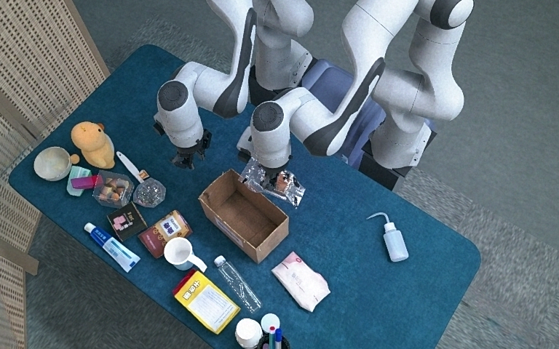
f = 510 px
> How long is the yellow snack package located at (212, 299), as best you can tell in m?
~0.18 metres
> Distance, the clear plastic bottle located at (235, 286) to the brown cardboard box located at (226, 206) in m?
~0.27 metres
> width of the yellow snack package located at (212, 299) in m?
~0.10 metres
